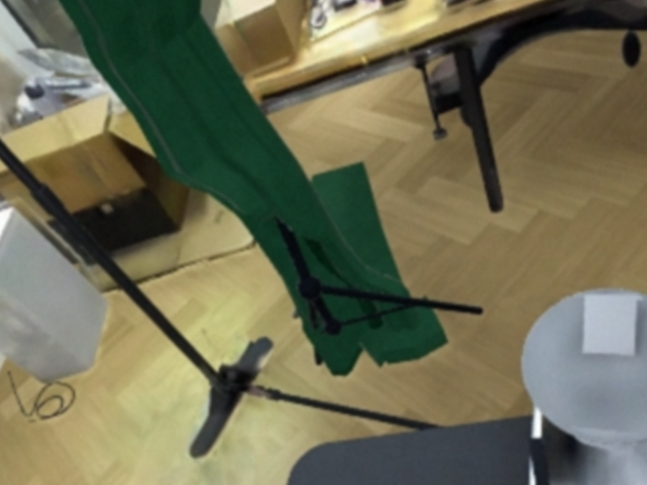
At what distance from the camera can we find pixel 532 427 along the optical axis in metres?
0.540

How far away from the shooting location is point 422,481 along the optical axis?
1.847ft

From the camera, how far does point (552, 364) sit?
1.056 ft

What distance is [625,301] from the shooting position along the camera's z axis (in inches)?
12.29

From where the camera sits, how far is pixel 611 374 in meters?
0.306

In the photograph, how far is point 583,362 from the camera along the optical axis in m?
0.316

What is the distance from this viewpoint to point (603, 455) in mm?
333

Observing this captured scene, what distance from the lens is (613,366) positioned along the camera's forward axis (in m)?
0.308

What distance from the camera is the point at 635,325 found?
0.315 m
